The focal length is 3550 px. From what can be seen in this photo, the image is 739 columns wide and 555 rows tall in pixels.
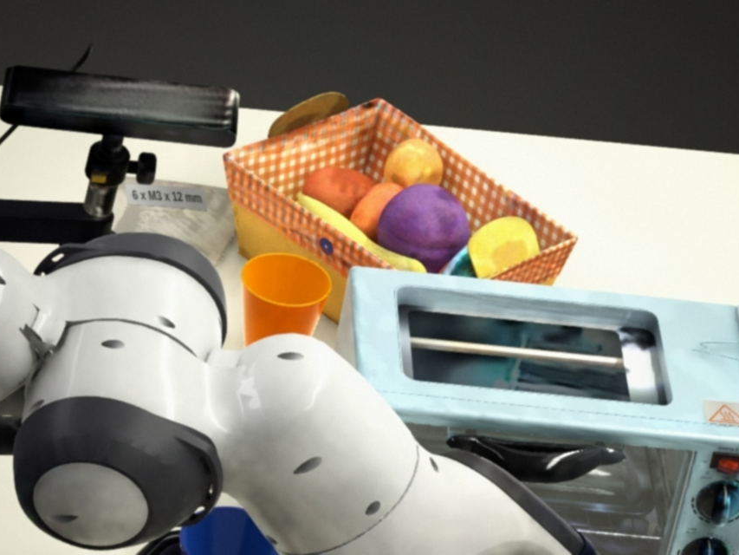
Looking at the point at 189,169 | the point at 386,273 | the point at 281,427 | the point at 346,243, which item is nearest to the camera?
the point at 281,427

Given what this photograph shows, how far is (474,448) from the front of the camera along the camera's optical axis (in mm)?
2664

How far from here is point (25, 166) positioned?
3.223 m

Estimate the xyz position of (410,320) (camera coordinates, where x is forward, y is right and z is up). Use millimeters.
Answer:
(2821, 32, -34)

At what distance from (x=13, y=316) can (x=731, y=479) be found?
2.610 feet

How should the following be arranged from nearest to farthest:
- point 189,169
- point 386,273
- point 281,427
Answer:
point 281,427, point 386,273, point 189,169

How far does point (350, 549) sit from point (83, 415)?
19.3 centimetres

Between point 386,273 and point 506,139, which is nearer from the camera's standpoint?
point 386,273

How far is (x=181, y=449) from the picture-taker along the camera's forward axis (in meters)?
2.073

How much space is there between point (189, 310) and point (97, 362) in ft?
0.263

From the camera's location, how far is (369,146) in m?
3.228

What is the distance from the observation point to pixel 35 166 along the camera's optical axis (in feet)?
10.582

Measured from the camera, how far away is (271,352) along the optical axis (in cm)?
212.3

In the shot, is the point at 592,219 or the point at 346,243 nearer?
the point at 346,243

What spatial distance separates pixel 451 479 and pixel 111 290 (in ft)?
0.796

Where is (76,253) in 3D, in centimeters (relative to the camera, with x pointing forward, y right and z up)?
(216.9, -17.9, 1.5)

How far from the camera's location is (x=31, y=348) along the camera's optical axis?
211.0 centimetres

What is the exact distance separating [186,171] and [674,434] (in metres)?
0.729

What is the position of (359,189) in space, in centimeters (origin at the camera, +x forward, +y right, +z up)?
(313.0, -0.8, 7.7)

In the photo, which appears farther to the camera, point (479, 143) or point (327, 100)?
point (479, 143)

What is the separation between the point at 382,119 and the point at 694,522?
0.631m

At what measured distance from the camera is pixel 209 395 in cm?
211.1

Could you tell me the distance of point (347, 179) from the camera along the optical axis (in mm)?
3129
